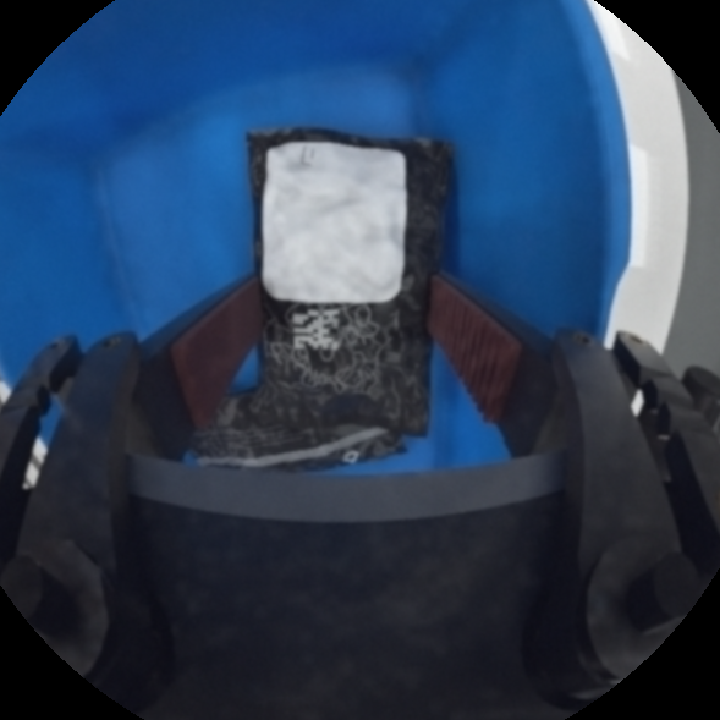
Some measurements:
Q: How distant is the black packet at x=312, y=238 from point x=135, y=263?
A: About 10.8 cm.
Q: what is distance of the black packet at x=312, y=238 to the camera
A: About 9.2 cm.
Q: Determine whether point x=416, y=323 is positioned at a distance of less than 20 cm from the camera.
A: Yes.
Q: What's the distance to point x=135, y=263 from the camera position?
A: About 11.8 cm.
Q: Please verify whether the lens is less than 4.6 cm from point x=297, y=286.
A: No.
